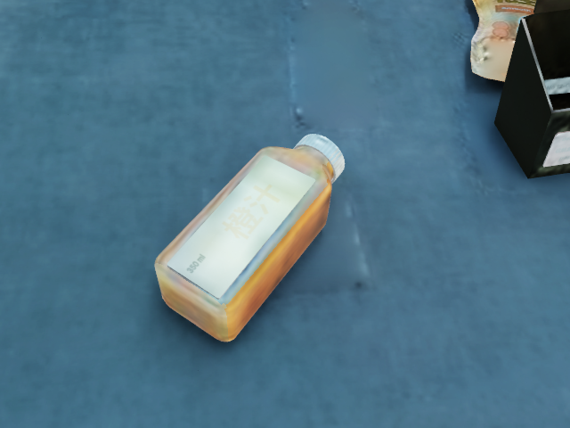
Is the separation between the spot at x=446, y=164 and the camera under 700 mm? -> Yes.
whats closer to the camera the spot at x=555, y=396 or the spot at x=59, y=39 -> It's the spot at x=555, y=396.
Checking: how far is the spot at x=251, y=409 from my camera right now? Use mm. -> Roughly 381 mm from the viewpoint.
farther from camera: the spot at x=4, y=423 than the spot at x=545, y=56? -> No.
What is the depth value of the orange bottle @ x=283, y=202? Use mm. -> Close to 400 mm.
